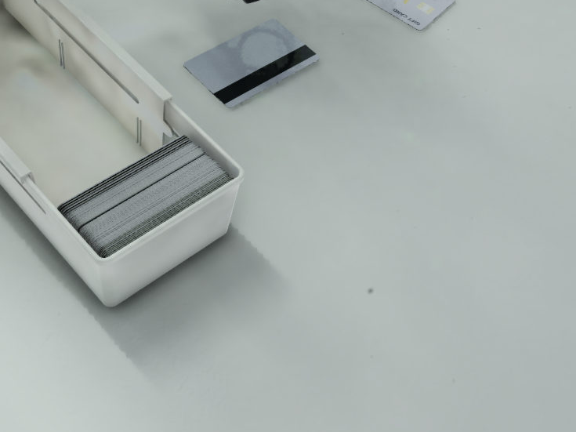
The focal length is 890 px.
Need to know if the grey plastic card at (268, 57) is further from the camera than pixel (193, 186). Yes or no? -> yes
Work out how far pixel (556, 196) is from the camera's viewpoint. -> 58.8 cm
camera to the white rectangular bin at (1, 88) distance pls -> 60.0 cm
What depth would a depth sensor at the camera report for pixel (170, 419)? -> 47.8 cm
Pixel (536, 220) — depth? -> 57.5 cm
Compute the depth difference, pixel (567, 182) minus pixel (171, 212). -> 11.0 cm
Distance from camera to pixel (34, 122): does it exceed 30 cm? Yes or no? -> yes
